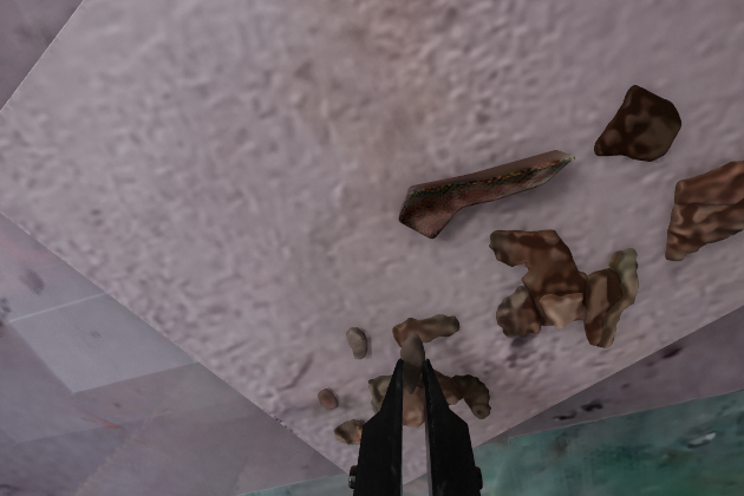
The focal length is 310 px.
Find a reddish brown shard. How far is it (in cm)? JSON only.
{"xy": [438, 210], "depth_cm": 12.0}
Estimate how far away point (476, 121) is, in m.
0.118
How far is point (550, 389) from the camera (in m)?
0.165
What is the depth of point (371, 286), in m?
0.143
